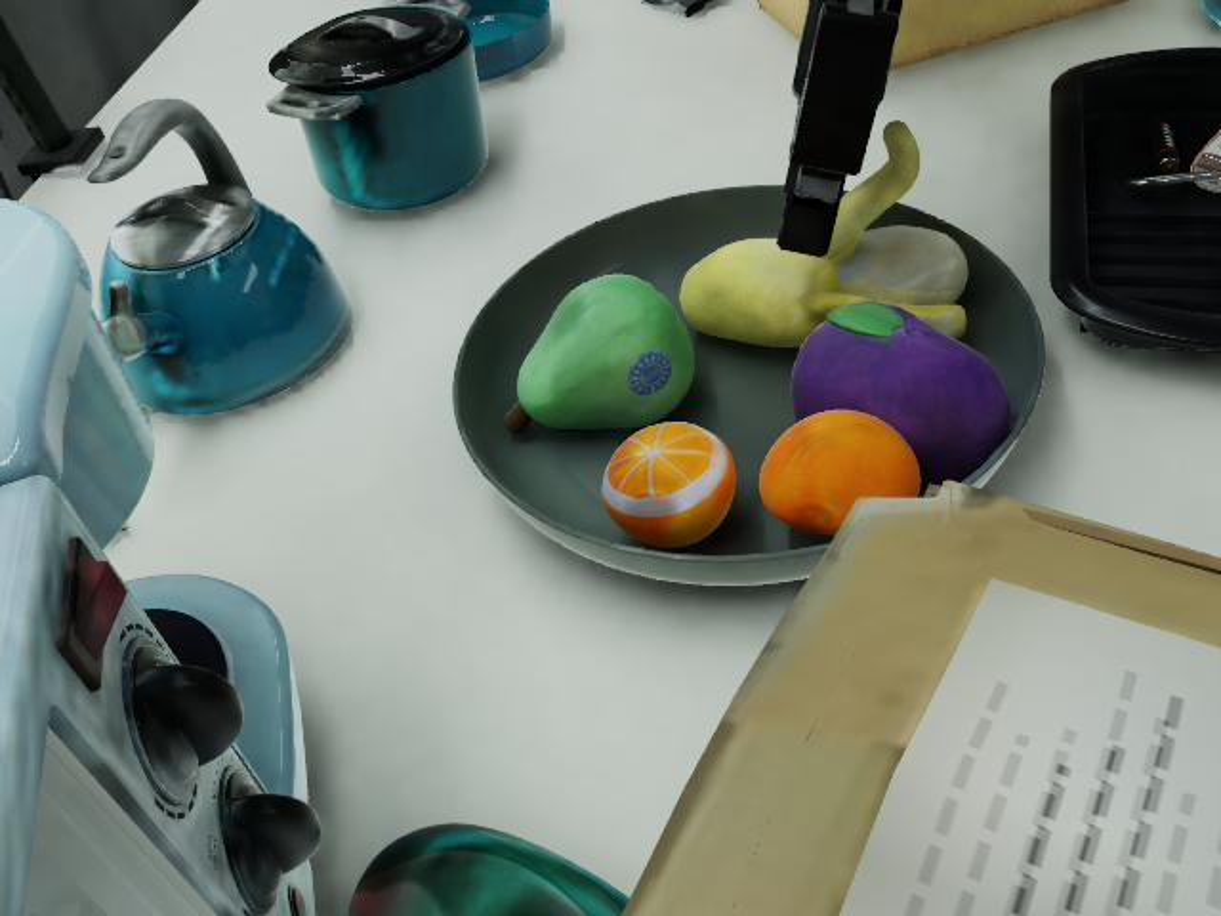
the green plush pear seen at (601, 361) est. width (cm): 7
foreground pick, the orange plush fruit seen at (806, 497) vs the teal pot seen at (384, 48): orange plush fruit
camera-nearest of the silver kettle lid seen at (182, 228) and the green plush pear seen at (601, 361): green plush pear
